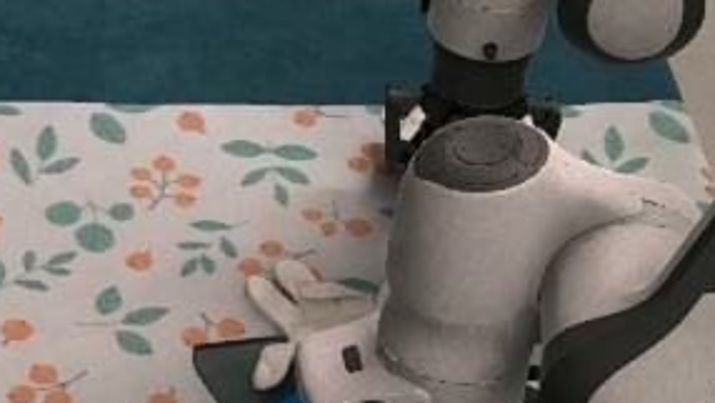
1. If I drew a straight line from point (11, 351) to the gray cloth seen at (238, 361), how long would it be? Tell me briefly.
Just about 0.6 feet.
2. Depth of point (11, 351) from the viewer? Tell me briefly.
Depth: 5.4 feet.
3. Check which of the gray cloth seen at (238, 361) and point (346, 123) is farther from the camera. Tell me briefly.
Looks like point (346, 123).
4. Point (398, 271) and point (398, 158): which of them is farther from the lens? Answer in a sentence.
Point (398, 158) is deeper.
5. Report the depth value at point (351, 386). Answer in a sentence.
I'd estimate 4.1 feet.
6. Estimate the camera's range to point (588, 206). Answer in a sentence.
It's 4.0 feet away.
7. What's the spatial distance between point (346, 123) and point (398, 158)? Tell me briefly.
Straight line: 0.5 feet.
